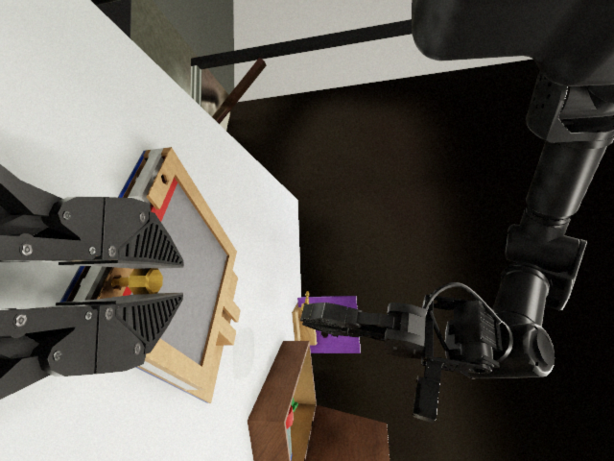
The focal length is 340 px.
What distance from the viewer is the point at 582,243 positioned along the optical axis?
620mm

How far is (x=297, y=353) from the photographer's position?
1.881 feet

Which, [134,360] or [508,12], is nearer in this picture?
[134,360]

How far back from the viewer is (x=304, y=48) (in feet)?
5.071

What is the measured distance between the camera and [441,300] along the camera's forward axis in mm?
514

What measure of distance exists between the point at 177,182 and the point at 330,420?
528 millimetres

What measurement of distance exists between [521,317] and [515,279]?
10.0cm

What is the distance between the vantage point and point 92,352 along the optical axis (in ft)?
0.387

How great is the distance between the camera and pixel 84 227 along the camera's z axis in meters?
0.116

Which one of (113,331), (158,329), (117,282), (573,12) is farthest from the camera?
(573,12)

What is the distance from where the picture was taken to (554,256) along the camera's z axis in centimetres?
62.9

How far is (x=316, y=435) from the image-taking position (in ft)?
1.872

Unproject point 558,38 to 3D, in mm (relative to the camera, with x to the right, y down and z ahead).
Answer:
(257, -195, 342)

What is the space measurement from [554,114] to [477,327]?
1.123 ft

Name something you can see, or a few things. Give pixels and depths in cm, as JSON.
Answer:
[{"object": "brass-gold peg", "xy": [147, 276], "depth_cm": 18.7}, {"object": "wooden-framed board", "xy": [169, 366], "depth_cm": 24.2}]

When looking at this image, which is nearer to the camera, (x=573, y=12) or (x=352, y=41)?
(x=573, y=12)

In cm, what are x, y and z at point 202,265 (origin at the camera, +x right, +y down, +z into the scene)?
(-9.5, 3.2, 30.7)
